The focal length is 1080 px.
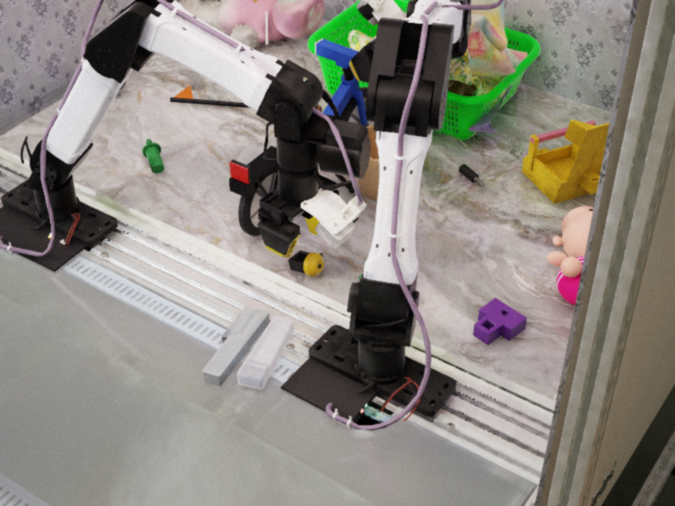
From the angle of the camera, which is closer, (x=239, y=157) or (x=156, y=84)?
(x=239, y=157)

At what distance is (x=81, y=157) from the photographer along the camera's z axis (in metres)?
1.622

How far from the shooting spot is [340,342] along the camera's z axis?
149.2 cm

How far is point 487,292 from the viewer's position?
1592 millimetres

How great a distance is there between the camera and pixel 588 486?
3.329 ft

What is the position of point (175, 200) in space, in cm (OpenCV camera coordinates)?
(-26.4, -8.5, 176.0)

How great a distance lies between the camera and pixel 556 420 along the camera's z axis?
977mm

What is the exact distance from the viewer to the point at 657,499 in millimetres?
2261

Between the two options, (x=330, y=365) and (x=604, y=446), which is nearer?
(x=604, y=446)

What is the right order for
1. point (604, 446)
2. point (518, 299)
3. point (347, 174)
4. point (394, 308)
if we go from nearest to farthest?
1. point (604, 446)
2. point (394, 308)
3. point (347, 174)
4. point (518, 299)

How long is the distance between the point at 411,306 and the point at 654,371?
0.310 m

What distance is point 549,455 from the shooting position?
101.0cm

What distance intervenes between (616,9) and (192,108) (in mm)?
770

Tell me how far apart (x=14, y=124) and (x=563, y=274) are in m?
1.074

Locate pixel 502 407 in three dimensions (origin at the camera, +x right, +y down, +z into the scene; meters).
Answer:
(0.217, 0.203, 1.422)

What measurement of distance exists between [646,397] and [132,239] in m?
0.815

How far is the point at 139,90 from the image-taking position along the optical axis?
6.623ft

